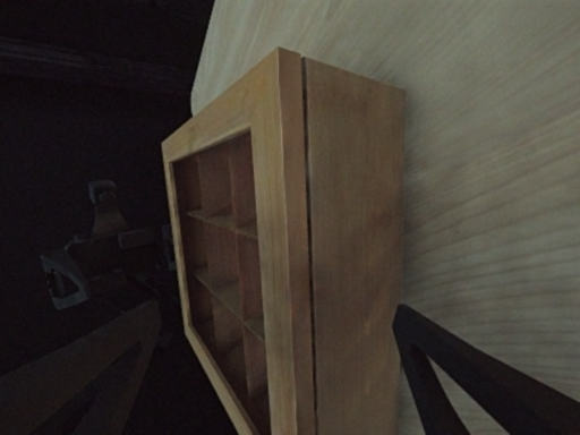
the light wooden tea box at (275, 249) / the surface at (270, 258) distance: 7 mm
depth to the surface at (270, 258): 109 mm
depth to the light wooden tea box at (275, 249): 104 mm
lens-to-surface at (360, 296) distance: 130 mm
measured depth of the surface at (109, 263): 335 mm
